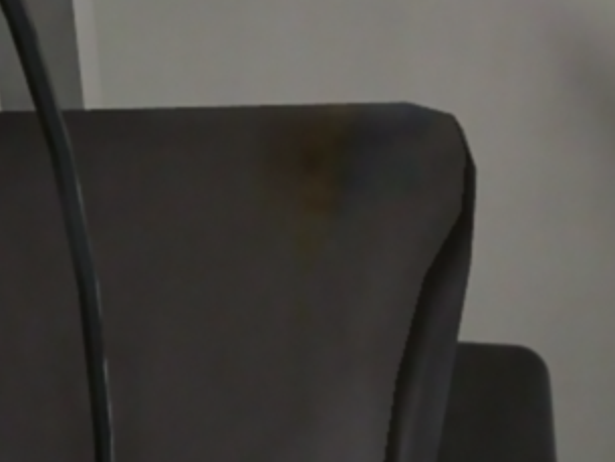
Find the depth of the point at [285, 396]. Use a full sentence.
The picture puts the point at [285, 396] at a depth of 12.7 in.
How far away does the point at [390, 297] sit from the point where this was shot? Use a full sentence.
The point at [390, 297] sits 14.0 in from the camera.
Is the point at [317, 414] at less than 20 in from the camera?
yes
Checking: how far is the point at [234, 206] from my camera right now? Use a full sentence.
The picture puts the point at [234, 206] at a depth of 14.5 in.
depth of the point at [257, 170]
Use a full sentence.
From the lens, the point at [257, 170] is about 14.9 in away.
